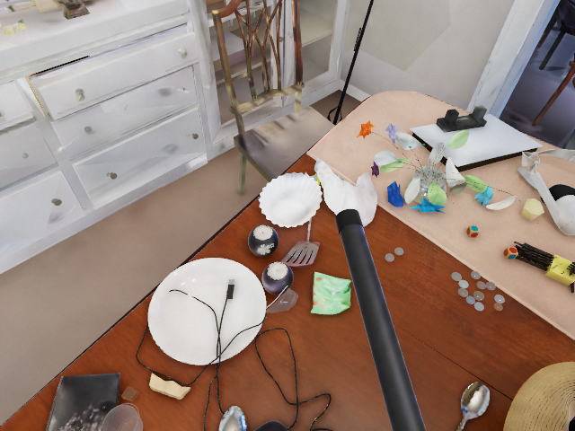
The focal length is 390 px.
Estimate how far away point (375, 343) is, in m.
0.336
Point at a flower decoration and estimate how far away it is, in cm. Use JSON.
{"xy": [428, 180], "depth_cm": 95.7}
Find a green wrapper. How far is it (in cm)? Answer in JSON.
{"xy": [326, 296], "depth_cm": 79.0}
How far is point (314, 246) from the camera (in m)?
0.866
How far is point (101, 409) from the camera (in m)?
0.641
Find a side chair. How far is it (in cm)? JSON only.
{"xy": [265, 147], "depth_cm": 161.8}
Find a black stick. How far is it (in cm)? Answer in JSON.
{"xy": [384, 361], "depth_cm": 32.5}
